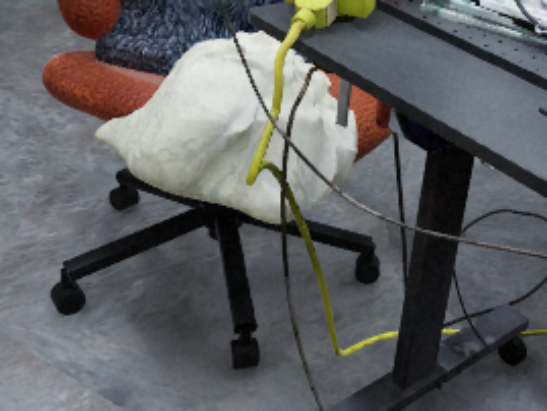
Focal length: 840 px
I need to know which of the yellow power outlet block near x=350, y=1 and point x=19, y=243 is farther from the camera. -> point x=19, y=243
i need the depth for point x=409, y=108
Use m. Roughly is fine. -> 0.8
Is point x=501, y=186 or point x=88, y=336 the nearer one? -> point x=88, y=336
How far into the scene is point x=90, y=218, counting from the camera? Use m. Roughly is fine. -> 2.0
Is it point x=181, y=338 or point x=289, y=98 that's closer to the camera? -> point x=289, y=98
